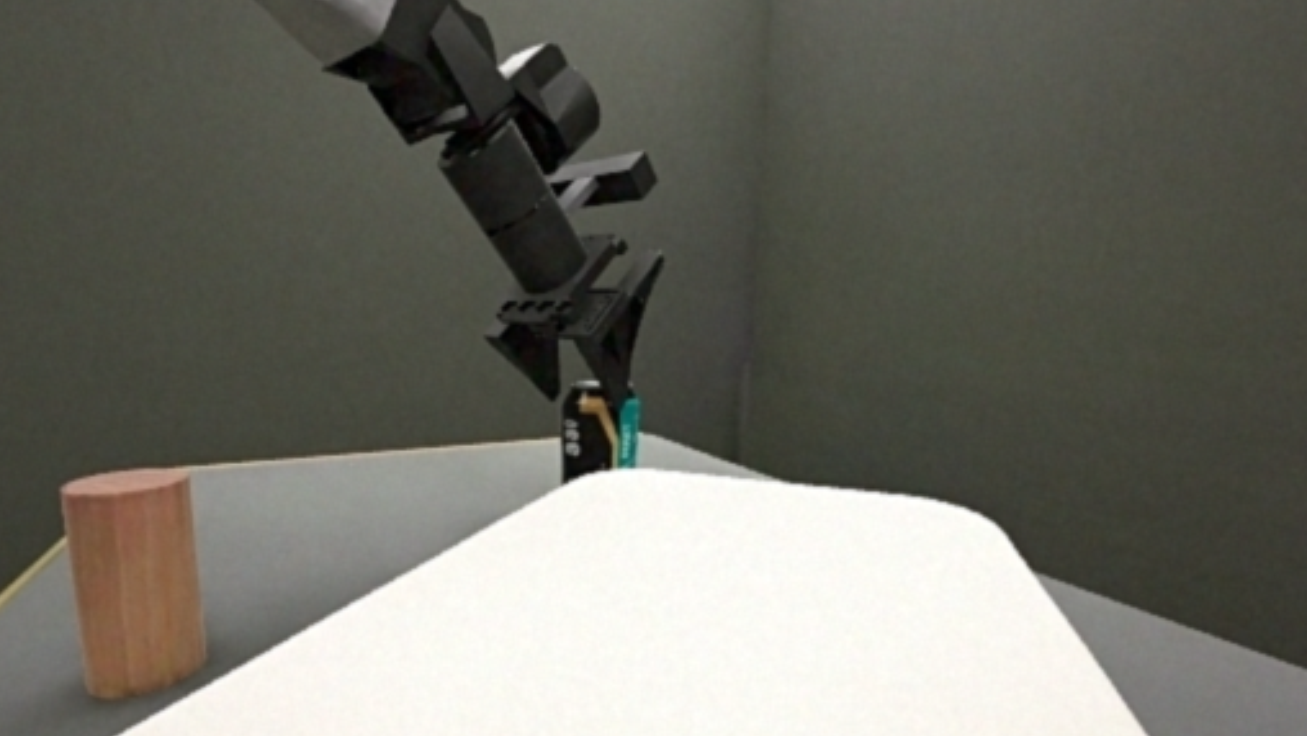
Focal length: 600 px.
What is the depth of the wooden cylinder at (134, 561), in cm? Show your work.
Actual span ≈ 9.9 cm
Endpoints: (123, 471), (150, 691)
Span in the image = sqrt((150 - 123)^2 + (691 - 471)^2) = 222 px
Distance from the camera = focal length * actual span / span in the image = 600 * 9.9 / 222 = 26.8 cm
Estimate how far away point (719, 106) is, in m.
1.779
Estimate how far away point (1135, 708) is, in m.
0.277
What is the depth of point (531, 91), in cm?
38.7
